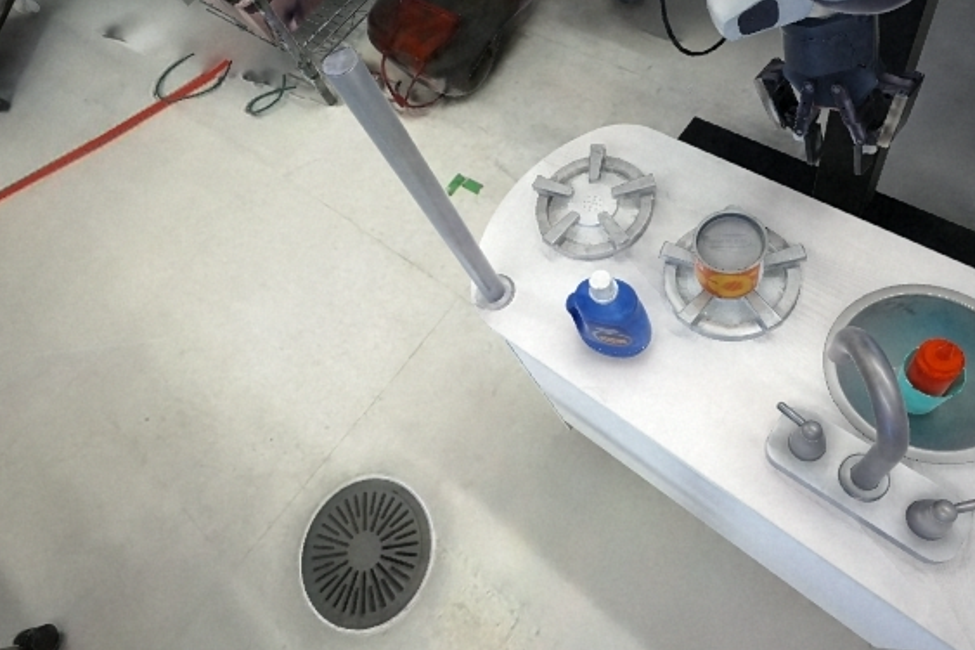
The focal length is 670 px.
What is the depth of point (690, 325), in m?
0.634
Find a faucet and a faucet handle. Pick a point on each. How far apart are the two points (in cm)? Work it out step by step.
Faucet: pixel (839, 351), depth: about 49.6 cm
Faucet handle: pixel (929, 524), depth: about 49.7 cm
Offset across the image: about 14.5 cm
Depth offset = 49.7 - 49.6 = 0.1 cm
Straight-line distance = sqrt(offset across the image^2 + depth offset^2) = sqrt(14.5^2 + 0.1^2) = 14.5 cm
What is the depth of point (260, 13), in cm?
142.1
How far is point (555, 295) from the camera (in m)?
0.712
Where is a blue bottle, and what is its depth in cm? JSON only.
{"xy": [610, 333], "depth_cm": 61.1}
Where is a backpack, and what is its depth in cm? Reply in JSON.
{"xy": [466, 0], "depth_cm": 147.1}
